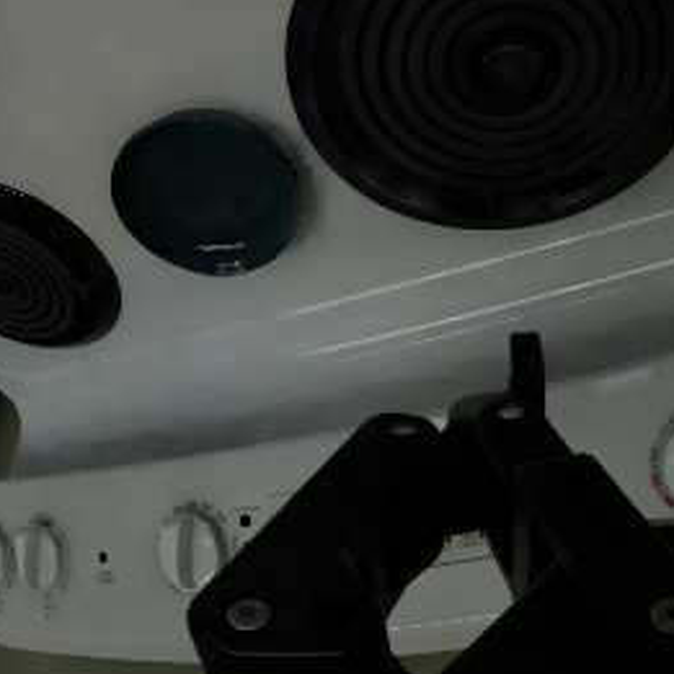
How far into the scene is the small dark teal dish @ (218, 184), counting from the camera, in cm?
43.5

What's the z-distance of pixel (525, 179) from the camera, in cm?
40.4

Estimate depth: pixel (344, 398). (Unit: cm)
52.9

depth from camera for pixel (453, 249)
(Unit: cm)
47.3

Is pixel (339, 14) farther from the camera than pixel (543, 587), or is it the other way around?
pixel (339, 14)

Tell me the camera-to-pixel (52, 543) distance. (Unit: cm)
51.6

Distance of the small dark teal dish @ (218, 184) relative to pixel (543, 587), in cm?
38.9

